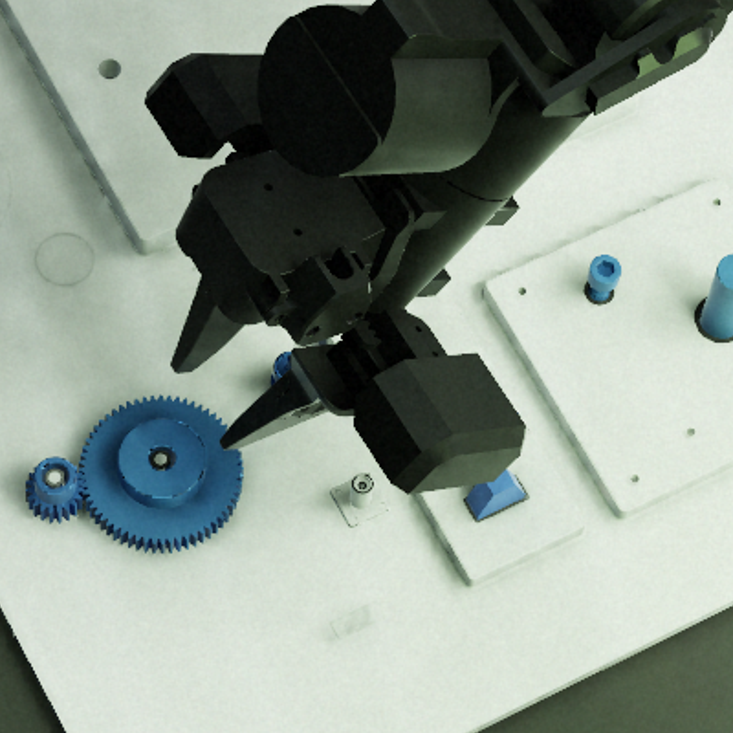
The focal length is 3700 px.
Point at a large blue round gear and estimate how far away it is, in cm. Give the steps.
Position in the image: (153, 499)
Edges: (82, 473), (243, 473)
Size in the image = 243 − 82 = 161 px
Actual size ≈ 6.1 cm
Distance = focal length × actual size / size in the image = 3700 × 6.1 / 161 = 140.2 cm
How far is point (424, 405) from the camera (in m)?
1.299
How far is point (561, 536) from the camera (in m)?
1.415
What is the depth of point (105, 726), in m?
1.370
